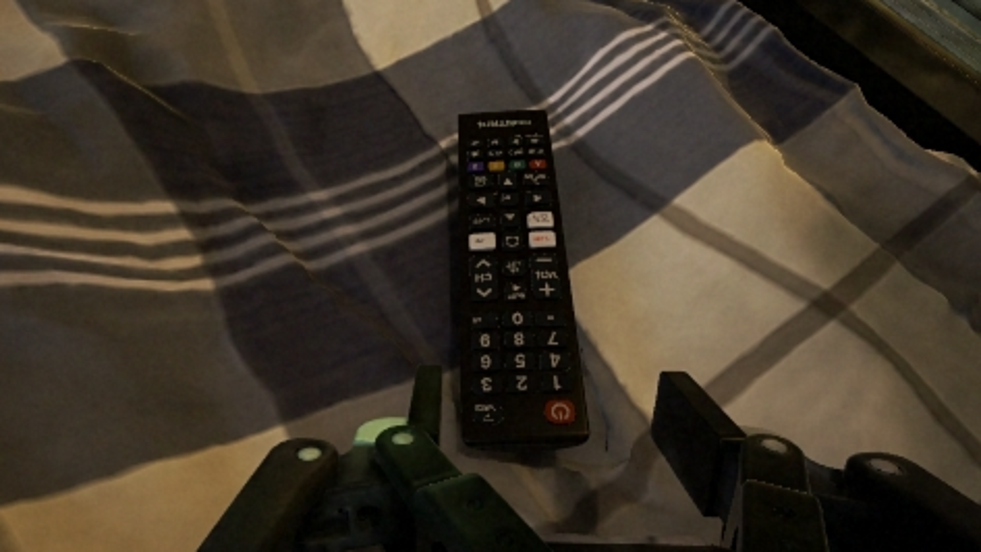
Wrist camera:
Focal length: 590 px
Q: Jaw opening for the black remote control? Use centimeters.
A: About 4.1 cm.
